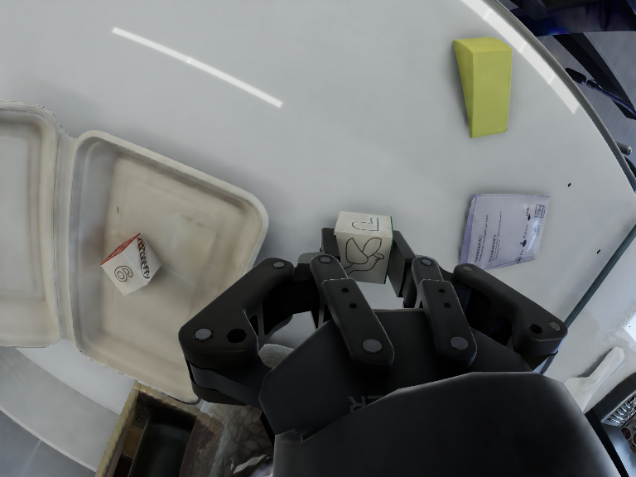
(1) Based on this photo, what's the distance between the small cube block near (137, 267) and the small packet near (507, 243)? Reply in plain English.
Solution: Approximately 28 cm.
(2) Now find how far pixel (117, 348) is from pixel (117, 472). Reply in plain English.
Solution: It's about 21 cm.
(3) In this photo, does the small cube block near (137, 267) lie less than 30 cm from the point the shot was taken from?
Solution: yes
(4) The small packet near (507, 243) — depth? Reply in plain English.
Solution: Estimated at 22 cm.
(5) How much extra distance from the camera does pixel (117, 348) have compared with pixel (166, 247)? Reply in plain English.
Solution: 4 cm behind.
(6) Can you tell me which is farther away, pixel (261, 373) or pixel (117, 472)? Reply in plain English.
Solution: Pixel (117, 472) is farther.
